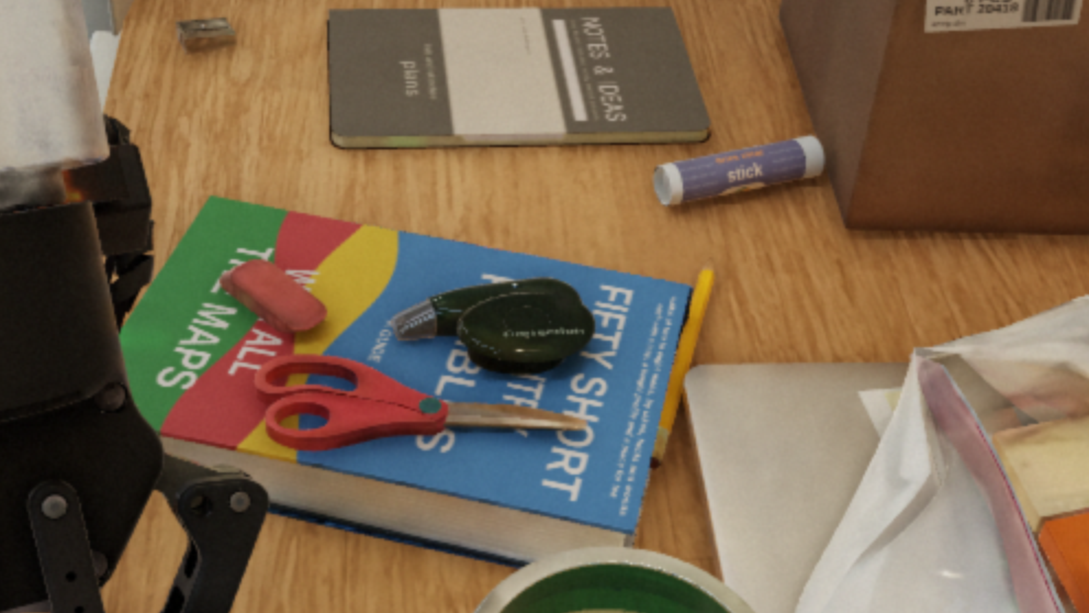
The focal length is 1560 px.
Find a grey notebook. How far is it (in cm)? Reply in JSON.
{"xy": [626, 69], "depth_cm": 89.6}
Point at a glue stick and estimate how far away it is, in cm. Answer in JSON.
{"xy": [769, 159], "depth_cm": 82.0}
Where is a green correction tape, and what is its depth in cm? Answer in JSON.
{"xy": [545, 313], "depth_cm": 67.2}
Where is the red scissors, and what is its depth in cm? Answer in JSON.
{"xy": [347, 427], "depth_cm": 62.5}
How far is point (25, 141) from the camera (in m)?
0.36
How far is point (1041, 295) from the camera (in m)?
0.78
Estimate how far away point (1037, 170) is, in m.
0.79
